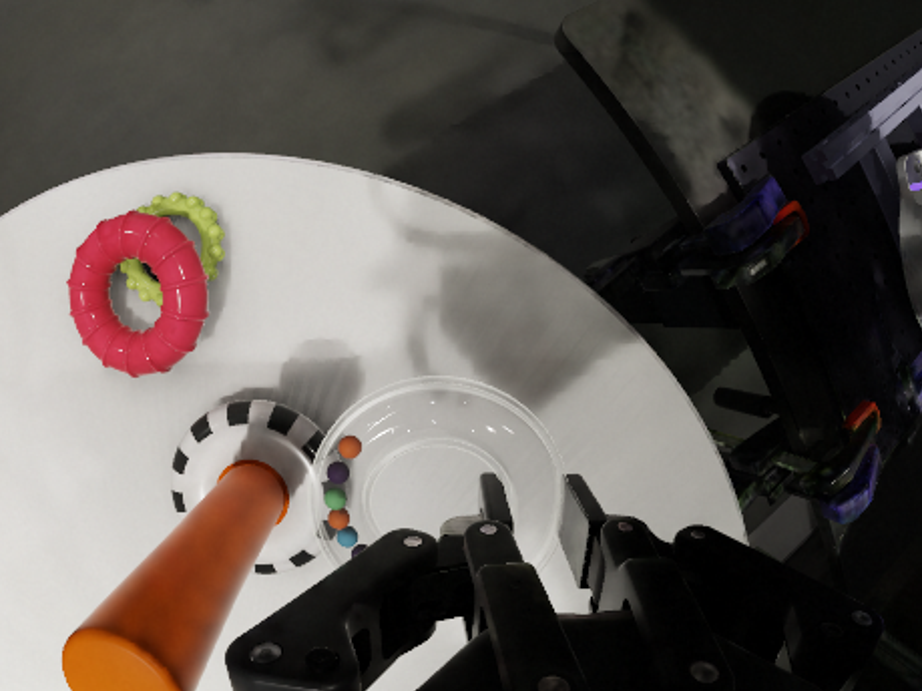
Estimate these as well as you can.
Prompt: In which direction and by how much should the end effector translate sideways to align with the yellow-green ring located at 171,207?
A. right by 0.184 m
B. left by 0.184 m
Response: B. left by 0.184 m

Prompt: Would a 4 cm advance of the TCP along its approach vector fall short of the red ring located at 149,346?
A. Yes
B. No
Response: A. Yes

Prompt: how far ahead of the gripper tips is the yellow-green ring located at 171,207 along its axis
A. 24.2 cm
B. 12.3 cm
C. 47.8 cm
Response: B. 12.3 cm

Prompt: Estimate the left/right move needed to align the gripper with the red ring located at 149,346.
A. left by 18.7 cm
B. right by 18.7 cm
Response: A. left by 18.7 cm

